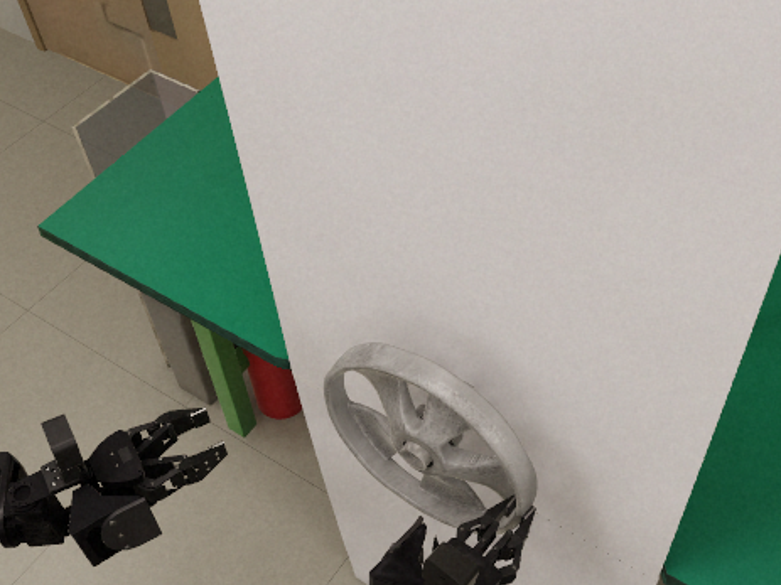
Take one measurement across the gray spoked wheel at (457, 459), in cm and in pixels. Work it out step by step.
True size ≈ 28.0 cm
Endpoints: (332, 365), (526, 510)
Size in pixels = √((526 - 332)² + (510 - 365)²) = 242 px
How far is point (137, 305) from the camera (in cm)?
267.7
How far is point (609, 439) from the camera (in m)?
1.087
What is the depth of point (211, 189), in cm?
172.5
